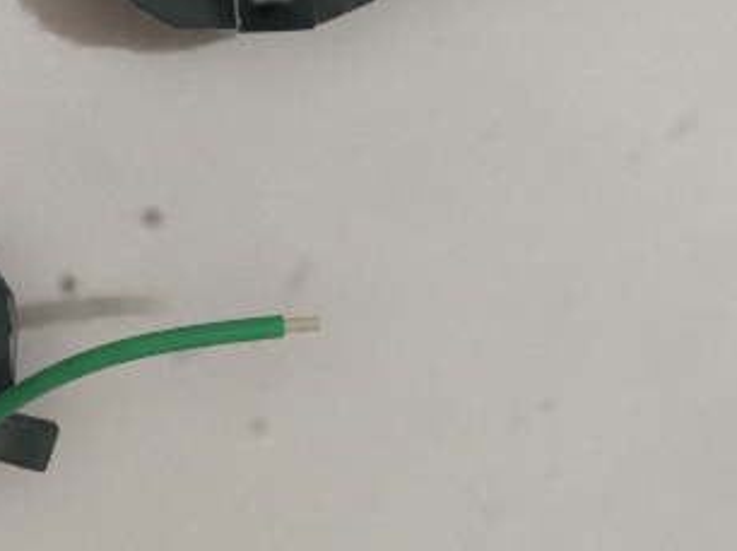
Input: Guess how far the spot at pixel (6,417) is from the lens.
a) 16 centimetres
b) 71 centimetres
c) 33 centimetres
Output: a
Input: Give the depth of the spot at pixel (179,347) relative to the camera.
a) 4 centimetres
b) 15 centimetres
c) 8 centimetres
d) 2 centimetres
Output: b
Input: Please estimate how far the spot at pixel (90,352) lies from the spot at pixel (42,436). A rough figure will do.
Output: 2 centimetres
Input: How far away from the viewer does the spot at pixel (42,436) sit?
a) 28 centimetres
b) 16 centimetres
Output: b
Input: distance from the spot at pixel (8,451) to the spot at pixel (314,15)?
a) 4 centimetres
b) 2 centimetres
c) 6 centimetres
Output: c
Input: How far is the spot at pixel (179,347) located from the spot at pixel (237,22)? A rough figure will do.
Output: 4 centimetres
